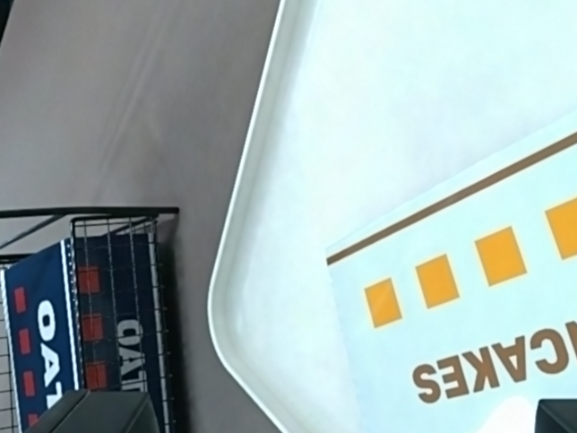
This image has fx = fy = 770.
The approach depth from the fingertips to pixel x=250, y=267 is about 242mm.
The gripper, to aim squarely at the black wire shelf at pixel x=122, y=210, must move in the image up.
Aiming the tool tip at pixel x=250, y=267 without moving forward requires 34mm left and 6mm up.
